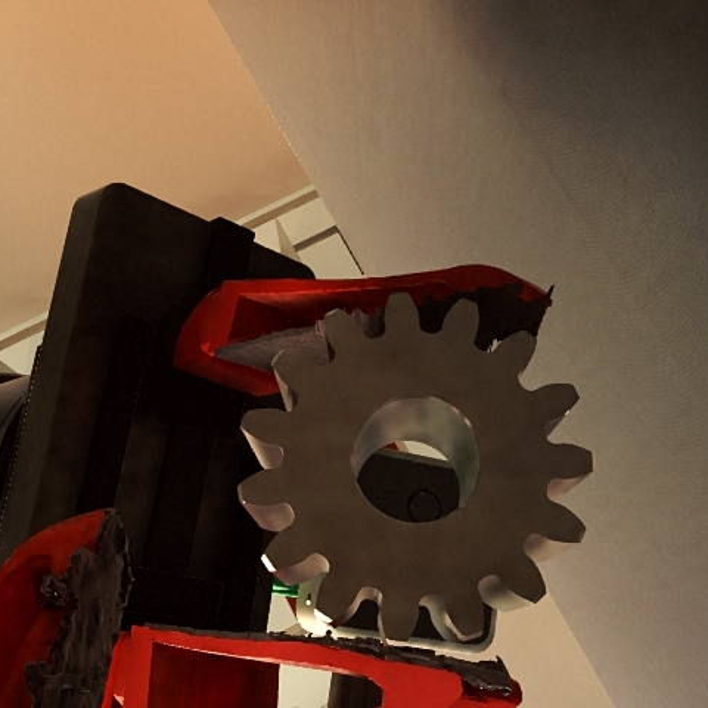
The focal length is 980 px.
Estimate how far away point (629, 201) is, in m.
0.323
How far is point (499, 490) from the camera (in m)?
0.114
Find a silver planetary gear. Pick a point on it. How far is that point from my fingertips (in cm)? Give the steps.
Where the fingertips would meet: pixel (449, 581), depth ≈ 10.1 cm
Silver planetary gear: pixel (323, 499), depth ≈ 11.4 cm
Forward = object depth − fingertip depth = 11.4 − 10.1 = 1.3 cm
Right of the fingertips ≈ -1.4 cm
Down from the fingertips ≈ -0.7 cm
Straight-line distance = √(forward² + right² + down²) = √(1.3² + (-1.4)² + (-0.7)²) = 2.0 cm
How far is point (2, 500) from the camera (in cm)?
17.2
